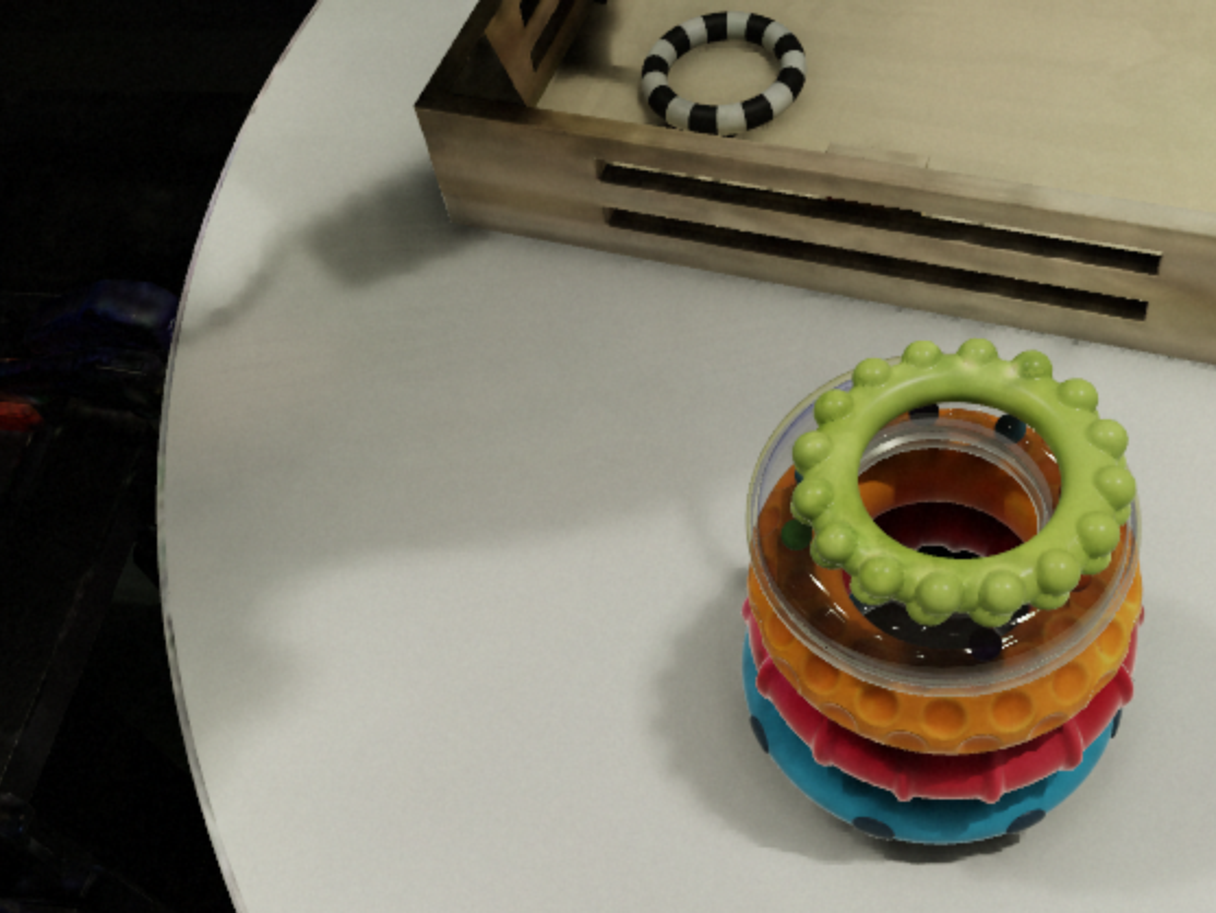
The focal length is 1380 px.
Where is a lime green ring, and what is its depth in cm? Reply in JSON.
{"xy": [824, 472], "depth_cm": 28.5}
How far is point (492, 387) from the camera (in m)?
0.45
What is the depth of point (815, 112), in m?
0.50
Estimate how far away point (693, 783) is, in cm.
36.9
